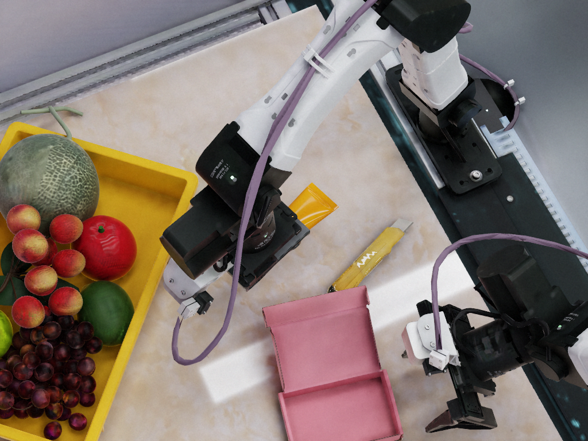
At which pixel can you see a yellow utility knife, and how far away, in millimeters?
(381, 245), 1553 millimeters

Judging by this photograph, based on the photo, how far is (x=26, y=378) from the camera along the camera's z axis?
1.441 m

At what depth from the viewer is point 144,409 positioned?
148.2 cm

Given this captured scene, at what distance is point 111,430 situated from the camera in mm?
1472

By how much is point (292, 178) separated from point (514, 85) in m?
0.323

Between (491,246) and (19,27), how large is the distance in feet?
2.171

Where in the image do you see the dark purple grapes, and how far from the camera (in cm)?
[28, 378], 144.5 cm

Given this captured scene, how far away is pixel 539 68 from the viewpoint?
5.476 feet

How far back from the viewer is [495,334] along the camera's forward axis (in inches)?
53.00

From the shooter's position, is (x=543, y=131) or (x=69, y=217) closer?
(x=69, y=217)

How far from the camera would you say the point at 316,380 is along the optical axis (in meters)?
1.469

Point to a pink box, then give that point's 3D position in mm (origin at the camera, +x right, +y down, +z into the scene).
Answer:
[324,368], at (36, 173, 1469)

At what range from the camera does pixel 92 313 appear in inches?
57.72

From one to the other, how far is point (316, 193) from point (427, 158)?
0.180 m

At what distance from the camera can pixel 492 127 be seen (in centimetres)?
163.4

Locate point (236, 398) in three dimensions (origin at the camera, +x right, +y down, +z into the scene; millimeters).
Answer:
(-68, 211, 1488)

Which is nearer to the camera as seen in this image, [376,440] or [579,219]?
[376,440]

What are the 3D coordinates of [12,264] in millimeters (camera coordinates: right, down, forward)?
(-333, 52, 1488)

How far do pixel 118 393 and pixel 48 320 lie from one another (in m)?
0.121

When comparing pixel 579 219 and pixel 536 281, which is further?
pixel 579 219
